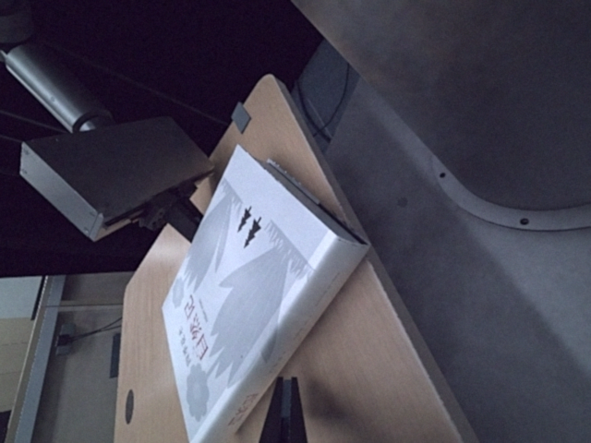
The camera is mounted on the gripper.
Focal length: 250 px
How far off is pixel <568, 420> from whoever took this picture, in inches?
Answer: Approximately 7.8 in.
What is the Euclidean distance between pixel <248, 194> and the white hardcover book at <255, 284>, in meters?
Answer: Approximately 0.071 m.
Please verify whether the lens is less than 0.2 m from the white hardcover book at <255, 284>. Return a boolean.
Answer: True
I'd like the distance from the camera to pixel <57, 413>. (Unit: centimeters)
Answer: Approximately 109.0 cm.
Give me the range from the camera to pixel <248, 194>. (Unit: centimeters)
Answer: Approximately 20.0 cm.
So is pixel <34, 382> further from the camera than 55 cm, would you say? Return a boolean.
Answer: True
